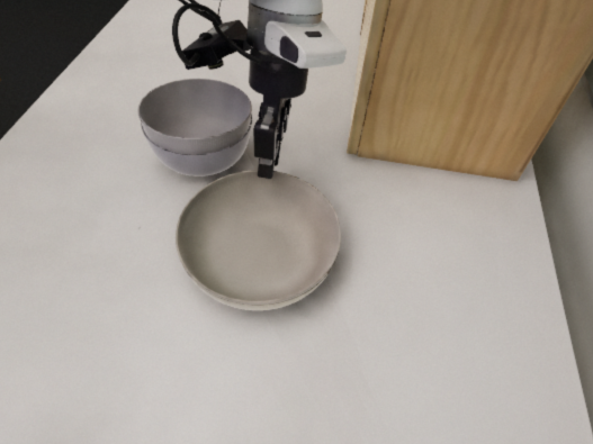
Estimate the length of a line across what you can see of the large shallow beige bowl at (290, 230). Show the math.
Actual span ≈ 22.0 cm
Edge pixels: (175, 237), (340, 237)
Apparent span = 340 - 175 = 165 px
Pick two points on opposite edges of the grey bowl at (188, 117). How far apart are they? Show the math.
Actual span ≈ 16.8 cm
Edge pixels: (138, 116), (250, 116)
Apparent span = 250 - 138 = 112 px
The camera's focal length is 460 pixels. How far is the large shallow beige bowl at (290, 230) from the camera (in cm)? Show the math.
Depth = focal length × actual span / apparent span = 460 × 22.0 / 165 = 61.3 cm
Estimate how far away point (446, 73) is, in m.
0.664
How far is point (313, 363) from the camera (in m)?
0.562
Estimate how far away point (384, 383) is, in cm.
55.5
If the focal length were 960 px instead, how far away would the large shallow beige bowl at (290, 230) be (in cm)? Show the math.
Depth = focal length × actual span / apparent span = 960 × 22.0 / 165 = 128.0 cm
